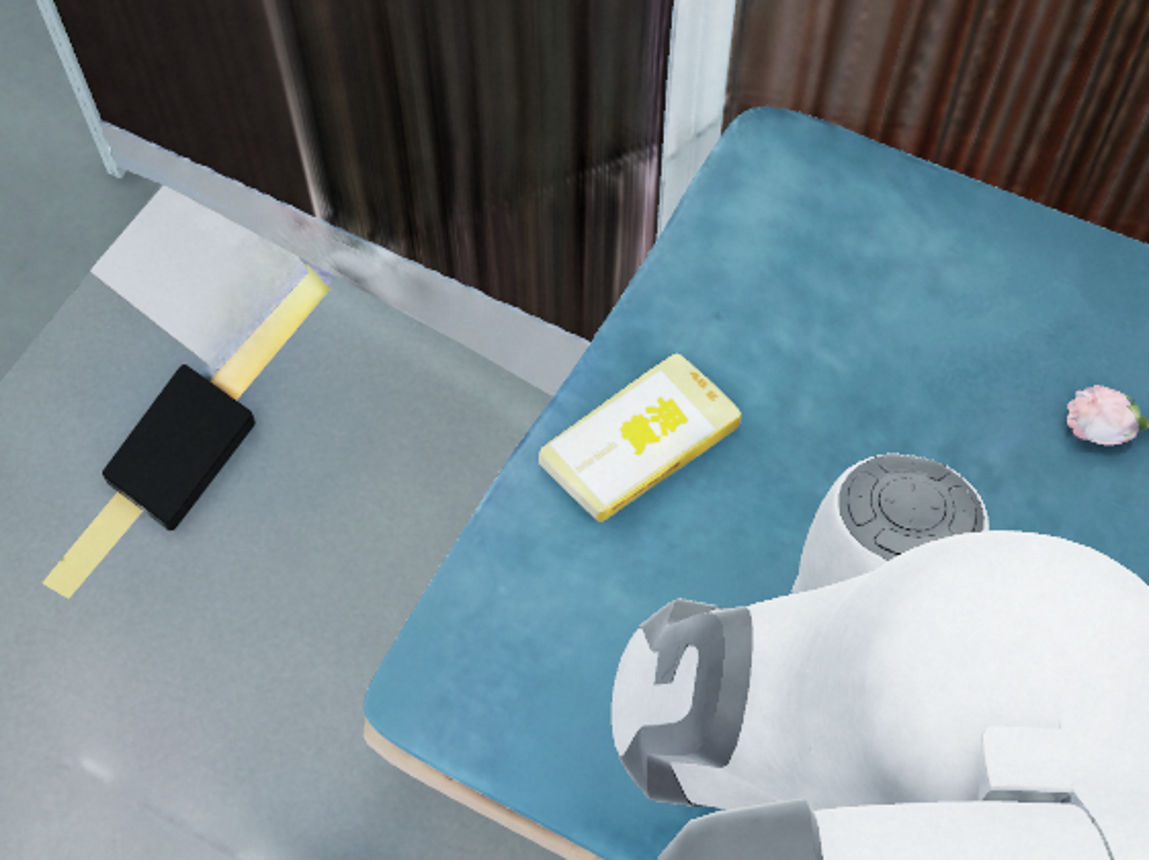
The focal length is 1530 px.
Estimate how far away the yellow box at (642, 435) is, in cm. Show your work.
Real size ≈ 15.1 cm
Edge pixels: (565, 490), (713, 385)
Size in pixels = √((713 − 565)² + (490 − 385)²) = 181 px
Distance from the camera = focal length × real size ÷ size in pixels = 1530 × 15.1 ÷ 181 = 127.6 cm
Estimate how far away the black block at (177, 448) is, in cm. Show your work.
Real size ≈ 19.8 cm
Edge pixels: (135, 505), (221, 390)
Size in pixels = √((221 − 135)² + (505 − 390)²) = 144 px
Distance from the camera = focal length × real size ÷ size in pixels = 1530 × 19.8 ÷ 144 = 210.4 cm
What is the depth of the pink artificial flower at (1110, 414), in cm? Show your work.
Real size ≈ 5.3 cm
Edge pixels: (1069, 414), (1140, 414)
Size in pixels = 1140 − 1069 = 71 px
Distance from the camera = focal length × real size ÷ size in pixels = 1530 × 5.3 ÷ 71 = 114.2 cm
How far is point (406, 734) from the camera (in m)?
1.109
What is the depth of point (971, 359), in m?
1.253
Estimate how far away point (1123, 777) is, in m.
0.383
